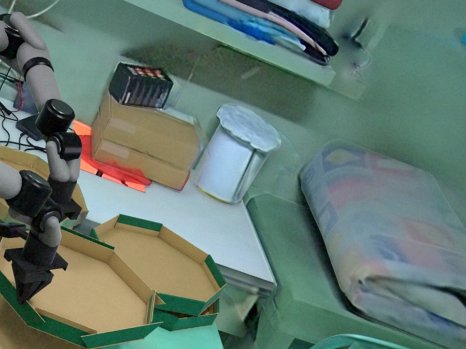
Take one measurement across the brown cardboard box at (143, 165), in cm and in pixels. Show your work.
Real size: about 30.2 cm
Edge pixels: (91, 134), (182, 188)
Apparent size = sqrt((182 - 91)^2 + (188 - 134)^2) = 106 px
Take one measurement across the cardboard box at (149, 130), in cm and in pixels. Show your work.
Real size: about 32.1 cm
Edge pixels: (98, 110), (201, 151)
Apparent size = sqrt((201 - 98)^2 + (151 - 110)^2) = 111 px
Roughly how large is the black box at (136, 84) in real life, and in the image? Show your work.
Real size: about 17.8 cm
Edge pixels: (109, 79), (171, 92)
Apparent size = sqrt((171 - 109)^2 + (92 - 79)^2) = 63 px
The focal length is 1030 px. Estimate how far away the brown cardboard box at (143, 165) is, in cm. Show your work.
Distance = focal length * real size / apparent size = 1030 * 30.2 / 106 = 293.5 cm
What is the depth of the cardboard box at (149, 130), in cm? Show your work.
Distance = focal length * real size / apparent size = 1030 * 32.1 / 111 = 297.9 cm
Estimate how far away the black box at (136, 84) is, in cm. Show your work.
Distance = focal length * real size / apparent size = 1030 * 17.8 / 63 = 291.0 cm
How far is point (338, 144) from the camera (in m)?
3.061
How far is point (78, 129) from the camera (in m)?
2.958
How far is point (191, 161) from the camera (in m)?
2.884
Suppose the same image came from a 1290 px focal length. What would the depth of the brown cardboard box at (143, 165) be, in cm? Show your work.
Distance = focal length * real size / apparent size = 1290 * 30.2 / 106 = 367.5 cm
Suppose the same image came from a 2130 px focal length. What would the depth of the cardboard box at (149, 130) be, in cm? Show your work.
Distance = focal length * real size / apparent size = 2130 * 32.1 / 111 = 616.0 cm
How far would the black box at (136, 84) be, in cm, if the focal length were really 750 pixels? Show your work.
Distance = focal length * real size / apparent size = 750 * 17.8 / 63 = 211.9 cm
